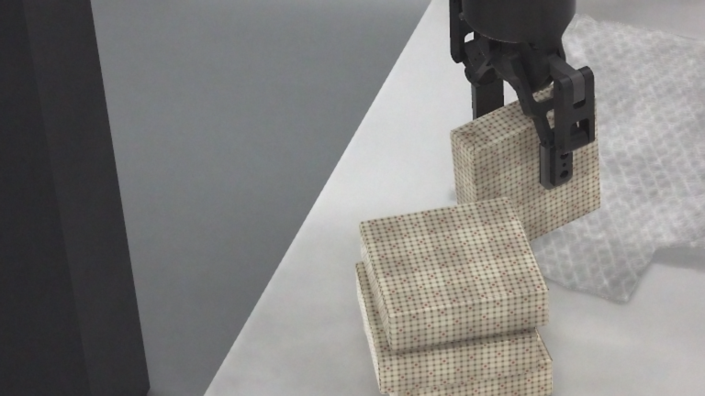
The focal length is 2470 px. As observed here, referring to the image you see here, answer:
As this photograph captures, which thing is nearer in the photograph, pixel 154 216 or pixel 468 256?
pixel 468 256

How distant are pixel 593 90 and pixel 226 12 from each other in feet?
6.009

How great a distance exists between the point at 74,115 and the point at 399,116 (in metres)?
0.679

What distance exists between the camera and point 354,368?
1655 mm

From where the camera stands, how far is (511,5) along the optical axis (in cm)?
158.6

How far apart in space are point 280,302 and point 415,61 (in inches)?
11.77

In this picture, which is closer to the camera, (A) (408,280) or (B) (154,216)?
(A) (408,280)

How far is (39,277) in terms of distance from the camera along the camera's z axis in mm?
2539

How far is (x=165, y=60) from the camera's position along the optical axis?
331.6 centimetres

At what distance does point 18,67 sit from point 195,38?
39.08 inches

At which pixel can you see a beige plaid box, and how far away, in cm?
[482, 289], 156.6 cm

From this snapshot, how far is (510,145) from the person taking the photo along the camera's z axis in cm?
167.2

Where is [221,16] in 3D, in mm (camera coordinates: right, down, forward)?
(-179, -249, 3391)

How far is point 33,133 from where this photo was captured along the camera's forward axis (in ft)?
7.932

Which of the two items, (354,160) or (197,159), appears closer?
(354,160)

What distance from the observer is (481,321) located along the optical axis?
1.567 metres

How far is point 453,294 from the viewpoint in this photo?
1563 millimetres

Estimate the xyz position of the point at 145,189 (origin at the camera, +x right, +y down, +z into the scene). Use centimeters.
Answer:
(-25.9, -1.1, 309.5)
